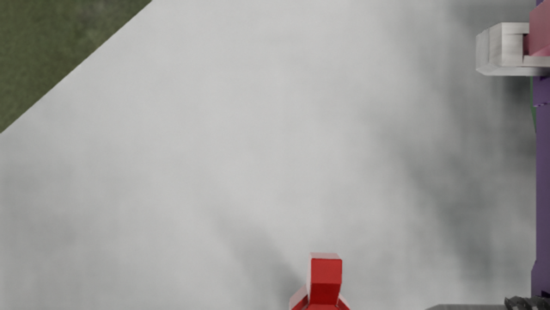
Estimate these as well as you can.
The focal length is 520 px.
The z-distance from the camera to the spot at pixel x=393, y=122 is 212 millimetres.
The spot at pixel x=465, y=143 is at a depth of 211 millimetres.
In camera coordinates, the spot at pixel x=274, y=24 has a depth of 216 millimetres.
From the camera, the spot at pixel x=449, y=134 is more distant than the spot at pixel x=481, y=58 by 68 millimetres.
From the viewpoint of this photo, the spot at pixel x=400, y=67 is 214 millimetres away.
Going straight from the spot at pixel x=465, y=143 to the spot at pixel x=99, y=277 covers 157 millimetres.
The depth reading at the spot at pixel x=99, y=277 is 210 millimetres.
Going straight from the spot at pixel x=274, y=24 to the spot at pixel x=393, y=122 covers 63 millimetres.
